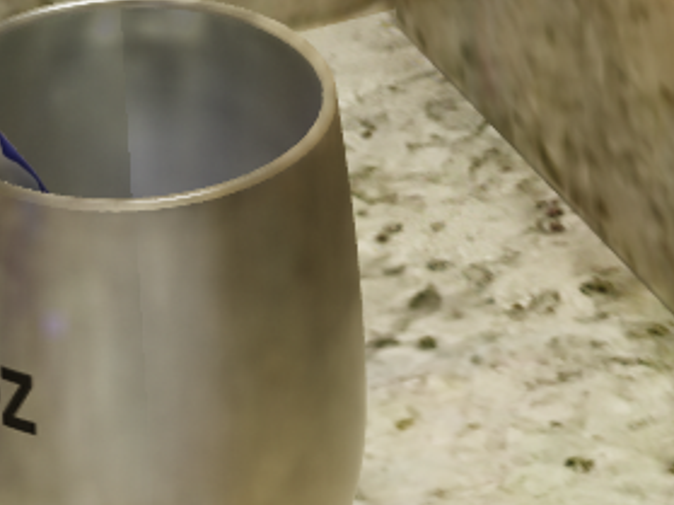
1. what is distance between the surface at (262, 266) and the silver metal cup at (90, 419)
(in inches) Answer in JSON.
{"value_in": 1.7}
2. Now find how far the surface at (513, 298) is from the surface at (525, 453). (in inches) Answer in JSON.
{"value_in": 2.3}
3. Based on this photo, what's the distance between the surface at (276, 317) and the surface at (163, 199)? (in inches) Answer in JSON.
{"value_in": 1.4}
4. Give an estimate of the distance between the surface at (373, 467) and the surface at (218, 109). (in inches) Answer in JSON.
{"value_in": 3.5}
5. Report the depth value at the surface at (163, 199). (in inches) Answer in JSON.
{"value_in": 34.8}
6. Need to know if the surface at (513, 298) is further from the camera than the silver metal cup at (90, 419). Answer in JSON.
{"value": true}
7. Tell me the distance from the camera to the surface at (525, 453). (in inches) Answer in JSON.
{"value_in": 39.7}
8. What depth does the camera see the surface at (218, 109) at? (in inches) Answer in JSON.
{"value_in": 37.9}
